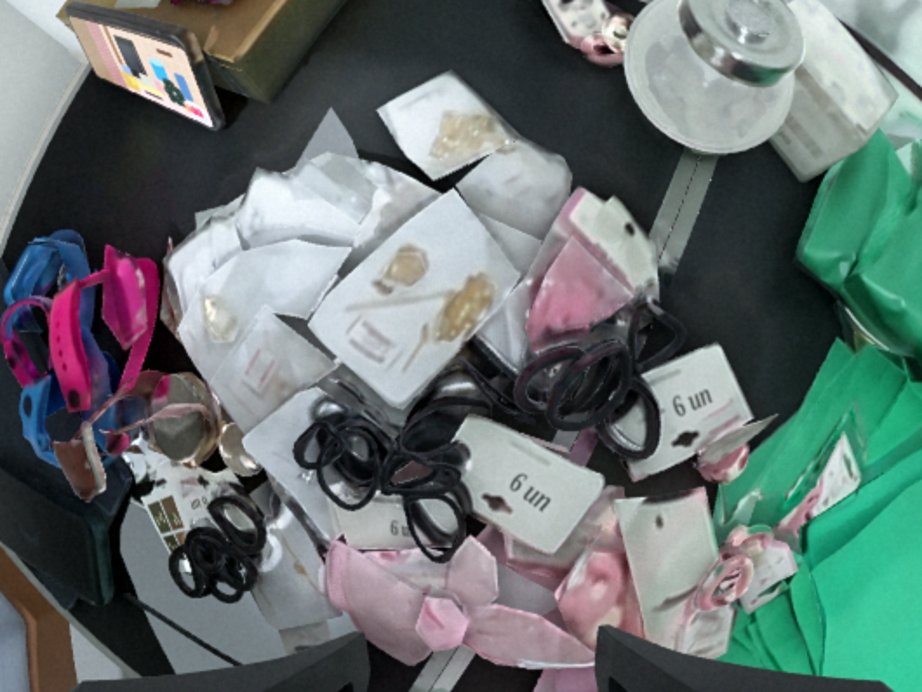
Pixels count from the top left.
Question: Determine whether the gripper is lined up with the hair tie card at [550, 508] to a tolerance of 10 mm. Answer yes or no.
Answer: no

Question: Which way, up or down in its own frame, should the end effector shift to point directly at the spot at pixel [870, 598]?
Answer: The gripper should go down.

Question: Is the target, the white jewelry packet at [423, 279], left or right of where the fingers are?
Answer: Easy: left.

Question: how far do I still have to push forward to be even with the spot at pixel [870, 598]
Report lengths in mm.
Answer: The spot at pixel [870, 598] is 86 mm ahead.

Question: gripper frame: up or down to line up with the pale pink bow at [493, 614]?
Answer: It's down.

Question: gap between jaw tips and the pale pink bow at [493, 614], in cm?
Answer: Something like 9.4 cm.

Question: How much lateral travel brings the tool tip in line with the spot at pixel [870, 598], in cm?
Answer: Around 22.0 cm to the right.

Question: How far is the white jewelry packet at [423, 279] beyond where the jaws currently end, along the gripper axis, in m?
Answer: That'd be 0.099 m.

